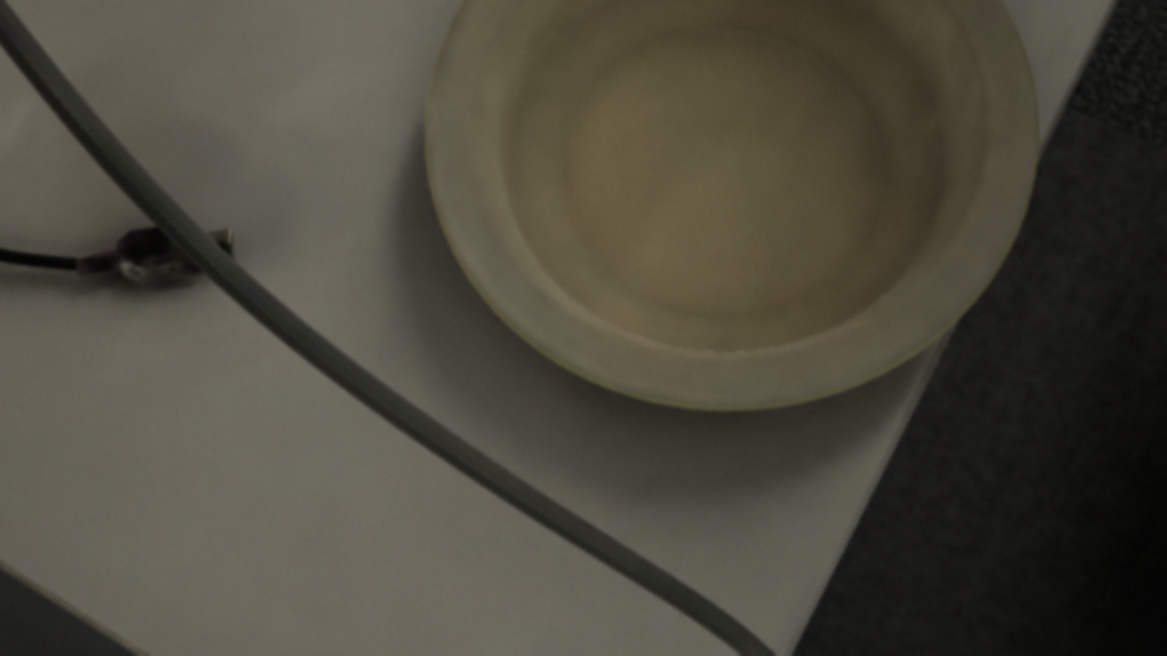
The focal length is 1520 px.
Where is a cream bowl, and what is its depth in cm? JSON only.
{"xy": [873, 97], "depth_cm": 43.2}
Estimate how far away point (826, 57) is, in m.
0.439
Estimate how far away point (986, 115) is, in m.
0.389
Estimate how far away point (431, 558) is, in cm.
40.8
